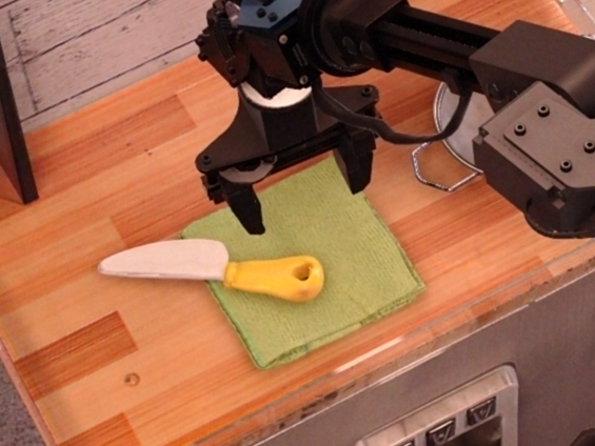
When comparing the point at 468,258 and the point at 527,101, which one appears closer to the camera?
the point at 527,101

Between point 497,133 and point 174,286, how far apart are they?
463 millimetres

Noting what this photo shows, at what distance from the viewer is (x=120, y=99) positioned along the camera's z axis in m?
1.336

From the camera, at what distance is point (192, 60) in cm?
134.8

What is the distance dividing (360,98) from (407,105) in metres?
0.168

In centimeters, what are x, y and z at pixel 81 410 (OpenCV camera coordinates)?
(-11.9, 10.4, 122.4)

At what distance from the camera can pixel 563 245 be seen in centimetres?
125.9

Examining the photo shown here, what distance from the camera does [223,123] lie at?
132.1cm

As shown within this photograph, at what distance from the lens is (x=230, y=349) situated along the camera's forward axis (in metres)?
1.238

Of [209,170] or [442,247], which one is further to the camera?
[442,247]

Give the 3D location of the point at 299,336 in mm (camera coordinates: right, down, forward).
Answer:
(1, 63, 1232)

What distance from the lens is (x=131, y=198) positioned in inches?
51.08

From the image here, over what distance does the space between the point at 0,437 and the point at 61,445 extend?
25.27 inches

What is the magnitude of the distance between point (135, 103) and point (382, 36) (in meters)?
0.407

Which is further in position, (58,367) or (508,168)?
(58,367)

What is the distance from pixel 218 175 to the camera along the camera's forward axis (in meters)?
1.152

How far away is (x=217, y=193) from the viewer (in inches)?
45.57

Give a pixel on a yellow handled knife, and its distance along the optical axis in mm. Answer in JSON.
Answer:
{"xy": [169, 259], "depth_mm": 1264}
